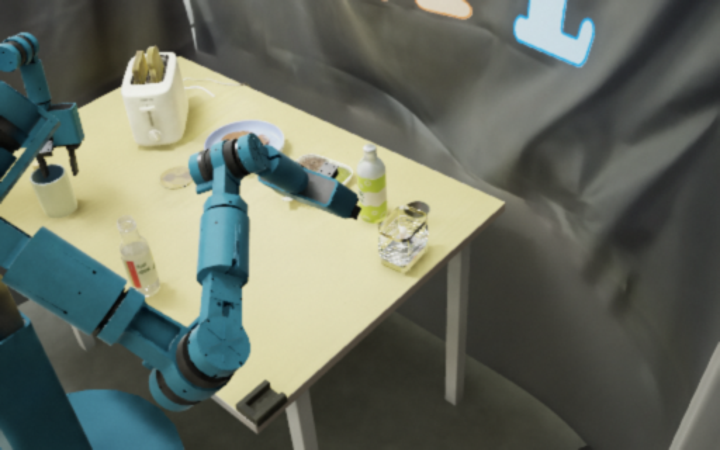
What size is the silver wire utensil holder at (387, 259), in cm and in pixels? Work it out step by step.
True span ≈ 14.6 cm
Opposite edges: (403, 205), (403, 272)
Span in the image = 272 - 205 = 67 px
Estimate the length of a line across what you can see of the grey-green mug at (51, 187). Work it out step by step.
True span ≈ 8.3 cm
Opposite edges: (35, 194), (70, 181)
Span in the image = √((70 - 35)² + (194 - 181)²) = 37 px
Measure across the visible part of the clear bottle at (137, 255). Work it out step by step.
True span ≈ 5.8 cm
Opposite edges: (122, 260), (150, 251)
Span in the image = √((150 - 122)² + (260 - 251)²) = 29 px
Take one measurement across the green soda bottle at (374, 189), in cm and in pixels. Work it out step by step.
True span ≈ 6.2 cm
Opposite edges: (358, 190), (386, 189)
Span in the image = √((386 - 358)² + (190 - 189)²) = 28 px
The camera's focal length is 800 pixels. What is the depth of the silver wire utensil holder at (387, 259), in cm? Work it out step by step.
Distance = focal length · true span / span in the image = 800 · 14.6 / 67 = 174.3 cm
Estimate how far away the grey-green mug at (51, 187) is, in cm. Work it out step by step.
Distance = focal length · true span / span in the image = 800 · 8.3 / 37 = 179.5 cm
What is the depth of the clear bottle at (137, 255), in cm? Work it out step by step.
Distance = focal length · true span / span in the image = 800 · 5.8 / 29 = 160.0 cm
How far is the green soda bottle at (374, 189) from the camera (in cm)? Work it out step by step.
Distance = focal length · true span / span in the image = 800 · 6.2 / 28 = 177.1 cm
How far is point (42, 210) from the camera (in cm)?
194.7
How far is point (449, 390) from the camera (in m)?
2.308
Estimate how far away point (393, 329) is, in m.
2.570
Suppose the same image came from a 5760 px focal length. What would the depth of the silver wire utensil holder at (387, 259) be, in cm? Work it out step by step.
Distance = focal length · true span / span in the image = 5760 · 14.6 / 67 = 1255.2 cm
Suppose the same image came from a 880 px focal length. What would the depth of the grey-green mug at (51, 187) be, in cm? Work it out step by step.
Distance = focal length · true span / span in the image = 880 · 8.3 / 37 = 197.4 cm
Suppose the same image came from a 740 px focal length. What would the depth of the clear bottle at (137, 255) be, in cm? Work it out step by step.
Distance = focal length · true span / span in the image = 740 · 5.8 / 29 = 148.0 cm
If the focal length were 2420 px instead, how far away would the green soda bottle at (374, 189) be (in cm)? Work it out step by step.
Distance = focal length · true span / span in the image = 2420 · 6.2 / 28 = 535.9 cm
